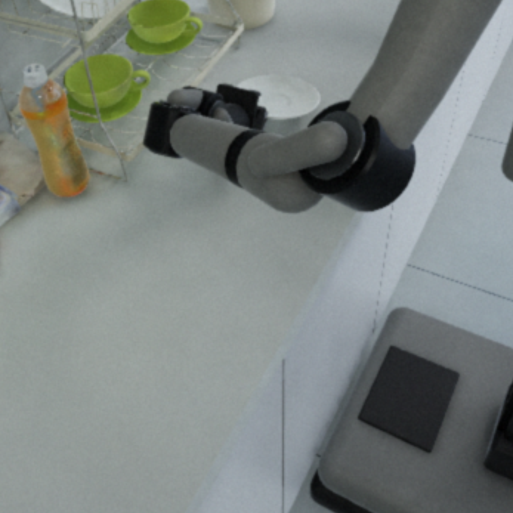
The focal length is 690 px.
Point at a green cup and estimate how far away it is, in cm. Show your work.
Pixel: (150, 17)
Edges: (131, 27), (188, 12)
Apparent span = sqrt((188 - 131)^2 + (27 - 12)^2) = 59 px
Real span ≈ 10.9 cm
Distance from the camera = focal length * real span / apparent span = 690 * 10.9 / 59 = 127.5 cm
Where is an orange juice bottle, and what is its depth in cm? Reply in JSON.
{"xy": [49, 98], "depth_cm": 92.2}
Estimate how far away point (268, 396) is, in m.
0.954
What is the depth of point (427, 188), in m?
1.729
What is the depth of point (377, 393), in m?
1.449
